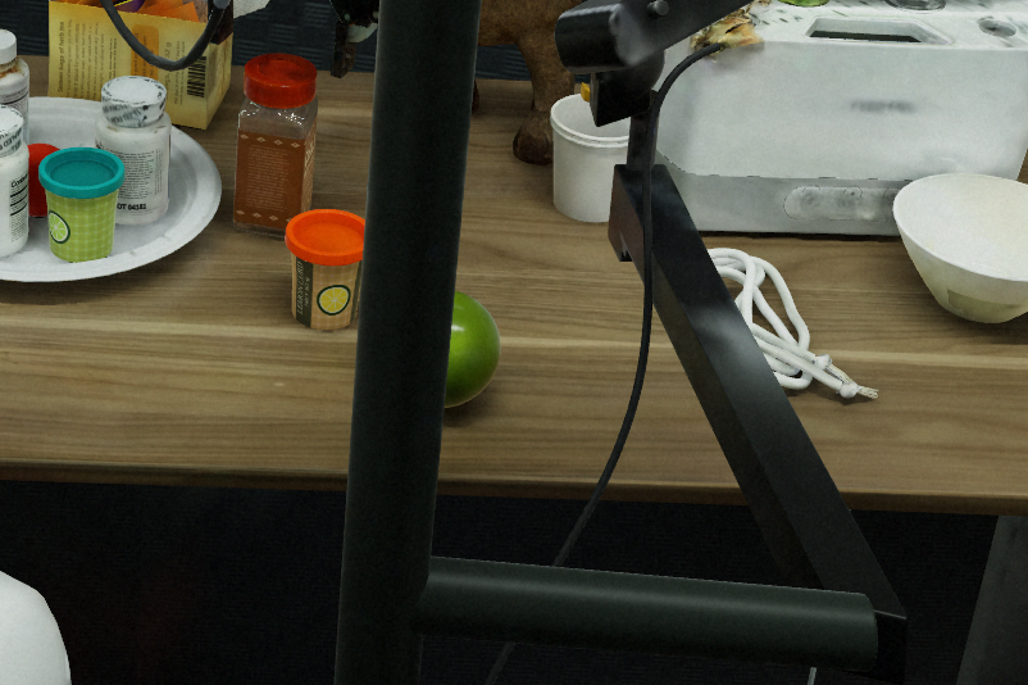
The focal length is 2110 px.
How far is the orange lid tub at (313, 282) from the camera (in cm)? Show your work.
Actual size ≈ 3.8 cm
Opposite edges: (292, 289), (358, 297)
Size in pixels = sqrt((358 - 292)^2 + (297 - 289)^2) = 66 px
Depth = focal length * actual size / size in pixels = 2110 * 3.8 / 66 = 121.5 cm
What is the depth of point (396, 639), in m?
0.65
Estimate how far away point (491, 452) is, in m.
1.13
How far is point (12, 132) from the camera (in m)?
1.22
